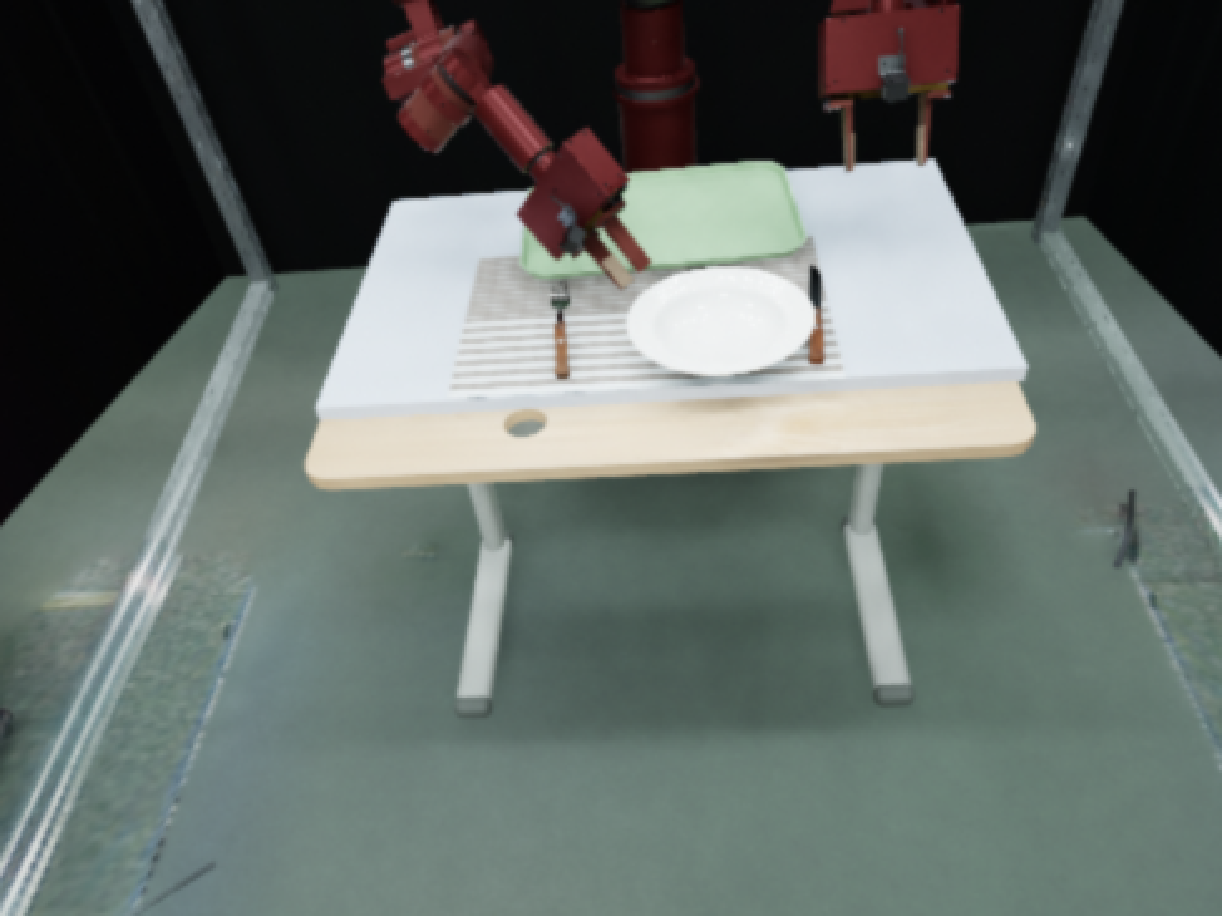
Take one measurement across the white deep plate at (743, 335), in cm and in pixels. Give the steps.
Actual size ≈ 21.3 cm
Edge pixels: (627, 321), (815, 321)
Apparent size = 815 - 627 = 188 px
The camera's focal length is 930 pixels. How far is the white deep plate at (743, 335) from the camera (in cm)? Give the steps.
Depth = focal length · actual size / apparent size = 930 · 21.3 / 188 = 105.4 cm
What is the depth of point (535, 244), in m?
1.28
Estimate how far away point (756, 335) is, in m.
1.09
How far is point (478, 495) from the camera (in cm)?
169.2
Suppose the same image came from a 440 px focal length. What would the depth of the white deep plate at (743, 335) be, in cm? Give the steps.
Depth = focal length · actual size / apparent size = 440 · 21.3 / 188 = 49.9 cm
